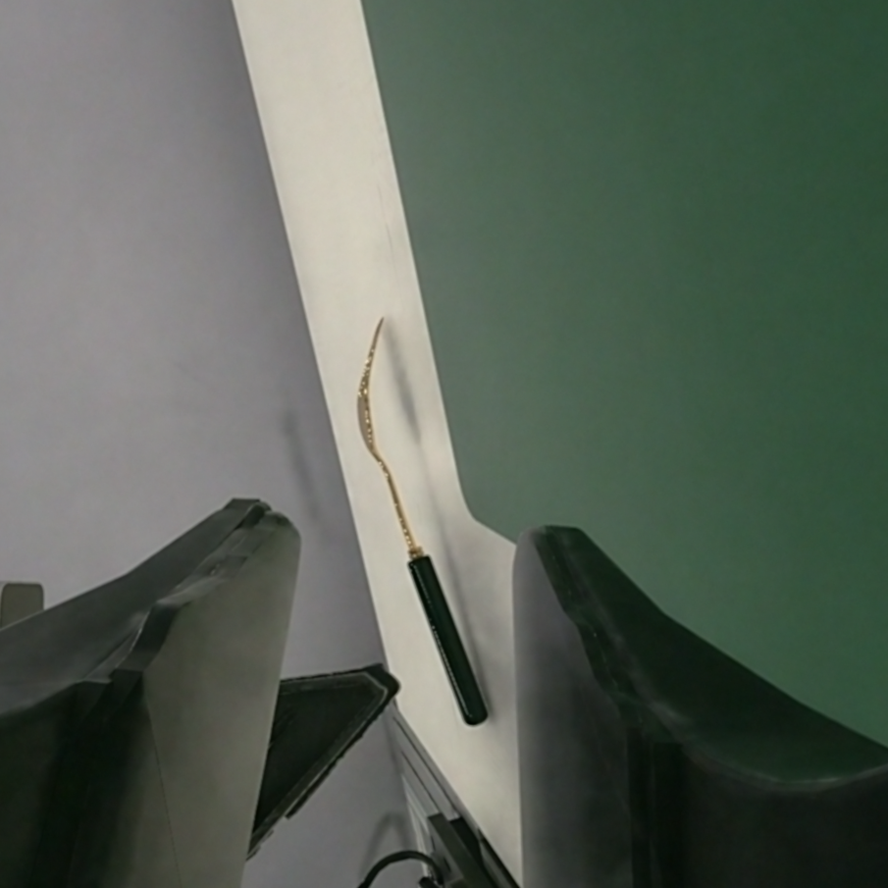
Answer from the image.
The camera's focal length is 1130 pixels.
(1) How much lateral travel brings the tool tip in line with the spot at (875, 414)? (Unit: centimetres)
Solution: 7.1 cm right
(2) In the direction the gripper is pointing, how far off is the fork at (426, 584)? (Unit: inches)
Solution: about 7.4 in
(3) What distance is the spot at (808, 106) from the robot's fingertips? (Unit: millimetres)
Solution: about 92 mm
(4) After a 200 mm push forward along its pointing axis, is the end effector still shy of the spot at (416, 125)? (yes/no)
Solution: yes
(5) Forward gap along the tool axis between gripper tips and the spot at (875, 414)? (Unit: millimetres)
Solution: about 34 mm
